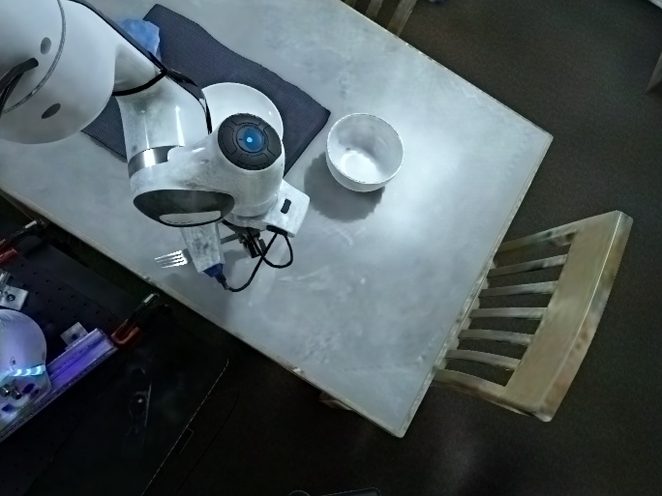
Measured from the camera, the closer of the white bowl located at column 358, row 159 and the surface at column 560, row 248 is the white bowl located at column 358, row 159.
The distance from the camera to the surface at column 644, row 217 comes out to 1.99m.
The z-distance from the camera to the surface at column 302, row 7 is 1.09m.
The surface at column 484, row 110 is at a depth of 1.08m.
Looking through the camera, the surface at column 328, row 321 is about 0.88m away.
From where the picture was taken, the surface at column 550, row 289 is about 0.96m away.
